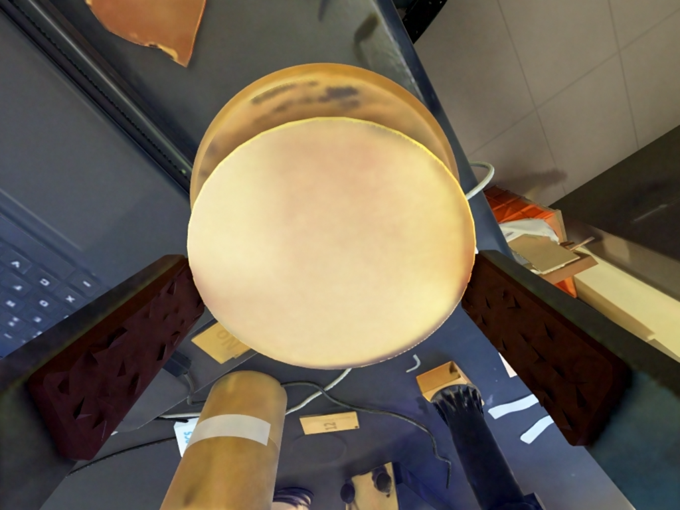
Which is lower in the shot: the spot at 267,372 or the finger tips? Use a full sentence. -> In the shot, the spot at 267,372 appears lower than the finger tips.
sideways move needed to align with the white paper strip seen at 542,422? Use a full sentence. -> The lateral move that lines the hand up with the white paper strip seen at 542,422 is 27.2 centimetres to the right.
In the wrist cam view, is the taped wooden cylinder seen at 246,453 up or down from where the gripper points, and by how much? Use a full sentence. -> The TCP, moving up or down in the tool frame to center on the taped wooden cylinder seen at 246,453, needs to go 20.1 centimetres down.
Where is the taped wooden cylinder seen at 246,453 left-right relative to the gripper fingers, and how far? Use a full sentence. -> The left-right offset of the taped wooden cylinder seen at 246,453 with respect to the end effector is 7.4 centimetres to the left.
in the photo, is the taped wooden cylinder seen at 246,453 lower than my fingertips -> Yes.
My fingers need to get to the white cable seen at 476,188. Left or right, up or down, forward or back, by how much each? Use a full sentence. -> Relative to the jaws and in their own frame, the white cable seen at 476,188 is 10.4 centimetres to the right, 0.5 centimetres up and 13.0 centimetres forward.
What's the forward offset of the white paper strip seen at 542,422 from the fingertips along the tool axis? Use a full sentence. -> In the gripper's forward direction, the gap from the tips to the white paper strip seen at 542,422 measures 17.1 centimetres.
